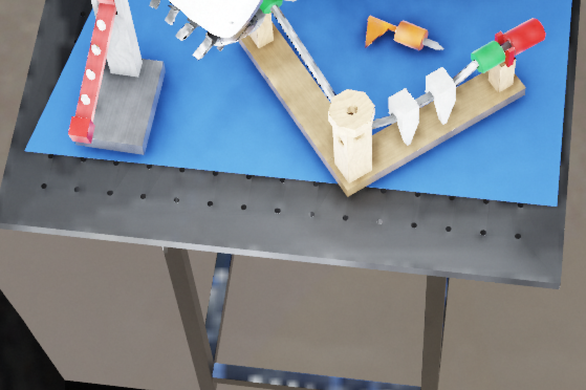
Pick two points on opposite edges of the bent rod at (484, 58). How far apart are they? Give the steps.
Actual size ≈ 5.6 cm
Edge pixels: (454, 76), (510, 43)
Apparent size = √((510 − 454)² + (76 − 43)²) = 65 px
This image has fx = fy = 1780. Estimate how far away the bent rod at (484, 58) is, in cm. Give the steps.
Depth = focal length × actual size ÷ apparent size = 1780 × 5.6 ÷ 65 = 153.4 cm
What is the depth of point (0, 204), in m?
1.573
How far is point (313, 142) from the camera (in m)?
1.572
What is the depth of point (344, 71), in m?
1.624
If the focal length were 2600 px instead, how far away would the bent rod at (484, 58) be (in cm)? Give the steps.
Depth = focal length × actual size ÷ apparent size = 2600 × 5.6 ÷ 65 = 224.0 cm
